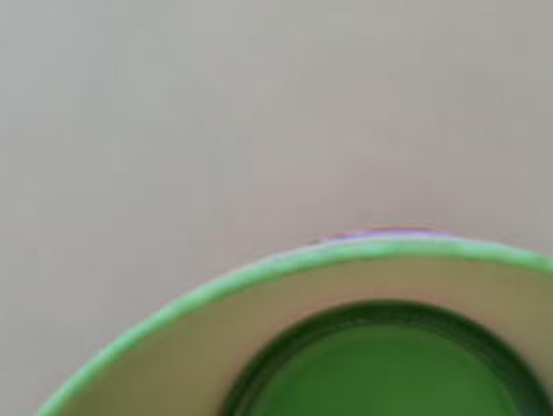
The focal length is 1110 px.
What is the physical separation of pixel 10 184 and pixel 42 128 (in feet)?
0.046

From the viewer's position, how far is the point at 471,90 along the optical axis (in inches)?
9.48

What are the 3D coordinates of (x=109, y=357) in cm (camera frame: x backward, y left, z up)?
(-8.5, 1.3, -1.1)

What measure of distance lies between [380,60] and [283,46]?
0.021 meters

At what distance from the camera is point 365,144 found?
9.54 inches

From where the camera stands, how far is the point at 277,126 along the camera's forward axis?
24.3cm

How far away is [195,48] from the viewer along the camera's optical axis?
244 millimetres

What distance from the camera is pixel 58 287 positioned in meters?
0.247

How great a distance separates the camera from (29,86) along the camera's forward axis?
24.7 cm

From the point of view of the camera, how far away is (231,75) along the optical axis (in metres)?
0.244

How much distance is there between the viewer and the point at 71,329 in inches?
9.72

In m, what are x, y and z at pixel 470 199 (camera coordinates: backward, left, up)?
(-0.241, -0.042, 0.002)

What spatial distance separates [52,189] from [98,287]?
23 millimetres

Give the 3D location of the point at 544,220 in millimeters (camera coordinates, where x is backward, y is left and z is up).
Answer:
(-240, -59, -3)

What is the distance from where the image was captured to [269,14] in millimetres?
243
